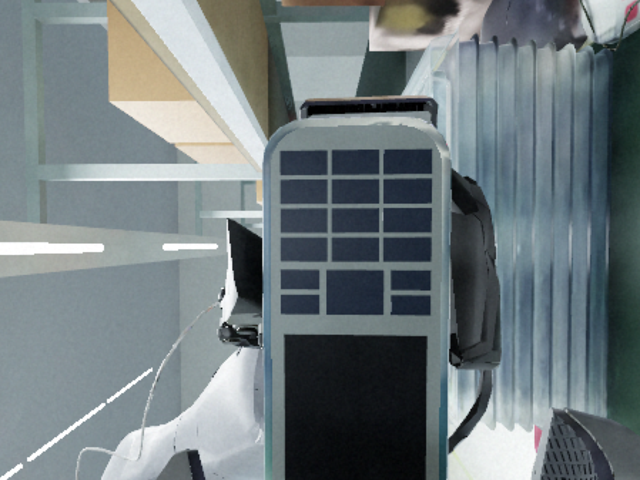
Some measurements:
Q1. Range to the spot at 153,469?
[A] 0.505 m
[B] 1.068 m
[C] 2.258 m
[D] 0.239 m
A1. A

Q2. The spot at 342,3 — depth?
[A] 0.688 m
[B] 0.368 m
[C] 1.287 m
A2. A

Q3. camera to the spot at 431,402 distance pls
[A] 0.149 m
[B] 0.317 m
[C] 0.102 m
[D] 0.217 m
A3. A

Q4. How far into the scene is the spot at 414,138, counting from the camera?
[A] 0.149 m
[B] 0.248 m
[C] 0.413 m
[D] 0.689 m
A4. A

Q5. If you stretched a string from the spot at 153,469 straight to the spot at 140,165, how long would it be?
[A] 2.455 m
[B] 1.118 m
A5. B

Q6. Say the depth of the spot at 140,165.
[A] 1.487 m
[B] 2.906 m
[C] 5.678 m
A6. A

